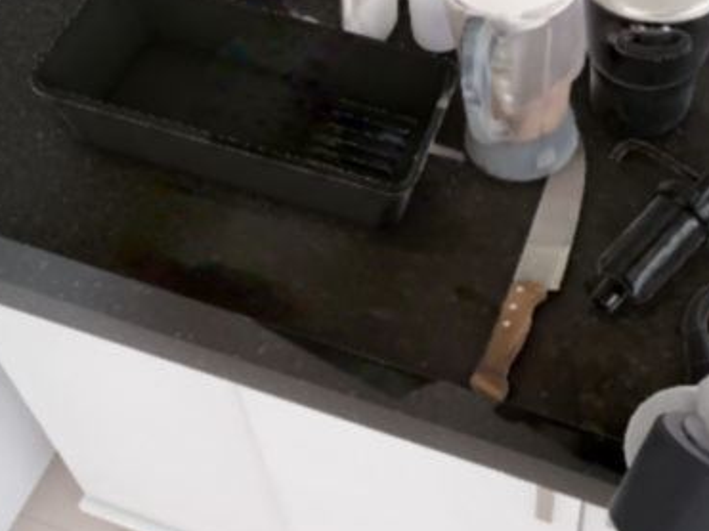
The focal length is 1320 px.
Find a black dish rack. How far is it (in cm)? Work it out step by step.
Pixel: (318, 86)
Opposite edges: (55, 38), (429, 148)
Size in the image = sqrt((429 - 55)^2 + (148 - 38)^2) = 390 px
Actual size ≈ 39.2 cm
Distance from the camera = focal length * actual size / size in the image = 1320 * 39.2 / 390 = 132.7 cm
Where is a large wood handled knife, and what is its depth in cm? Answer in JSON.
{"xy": [534, 279], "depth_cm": 124.5}
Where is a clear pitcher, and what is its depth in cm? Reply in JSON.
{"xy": [528, 138], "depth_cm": 127.2}
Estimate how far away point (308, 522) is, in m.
1.68
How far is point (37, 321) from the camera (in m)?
1.52
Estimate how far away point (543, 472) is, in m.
1.16
